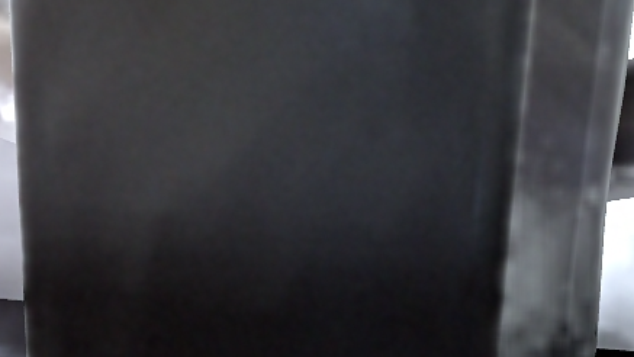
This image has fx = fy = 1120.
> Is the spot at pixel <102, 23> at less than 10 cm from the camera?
Yes.
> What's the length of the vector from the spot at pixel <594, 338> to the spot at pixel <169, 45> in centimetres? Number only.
7.2
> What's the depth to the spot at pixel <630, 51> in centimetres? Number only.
11.9
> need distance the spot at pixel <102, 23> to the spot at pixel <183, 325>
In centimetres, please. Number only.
2.1
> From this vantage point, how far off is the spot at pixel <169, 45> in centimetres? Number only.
7.2
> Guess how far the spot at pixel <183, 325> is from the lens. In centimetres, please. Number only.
7.7
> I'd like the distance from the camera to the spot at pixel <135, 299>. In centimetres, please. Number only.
7.8
